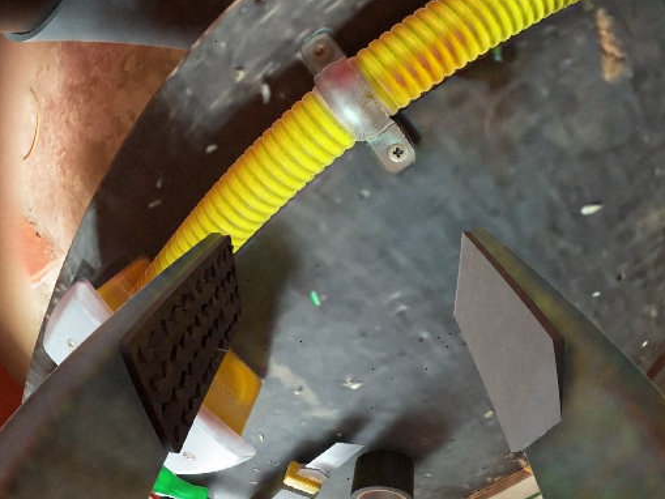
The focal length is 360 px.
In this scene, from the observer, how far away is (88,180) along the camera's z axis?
1.209 meters

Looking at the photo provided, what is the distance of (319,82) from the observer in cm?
10.4

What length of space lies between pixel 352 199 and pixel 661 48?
0.152 m

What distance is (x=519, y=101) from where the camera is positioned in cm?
11.3

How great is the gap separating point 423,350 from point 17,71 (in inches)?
76.82

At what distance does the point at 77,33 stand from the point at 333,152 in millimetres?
353

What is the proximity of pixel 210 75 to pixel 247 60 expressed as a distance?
17 millimetres

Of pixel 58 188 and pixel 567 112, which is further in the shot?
pixel 58 188

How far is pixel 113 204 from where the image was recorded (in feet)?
0.530

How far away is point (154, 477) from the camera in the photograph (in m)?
0.046

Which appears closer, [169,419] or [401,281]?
[169,419]

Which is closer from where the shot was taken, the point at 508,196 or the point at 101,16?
the point at 508,196

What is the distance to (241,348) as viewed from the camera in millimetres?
183

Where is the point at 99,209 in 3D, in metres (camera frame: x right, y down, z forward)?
(-0.124, -0.024, 0.164)

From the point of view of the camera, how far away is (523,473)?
189 mm

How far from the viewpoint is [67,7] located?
0.666 feet

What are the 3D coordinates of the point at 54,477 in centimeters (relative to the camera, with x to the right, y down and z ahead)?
(-3.2, 2.4, 2.6)
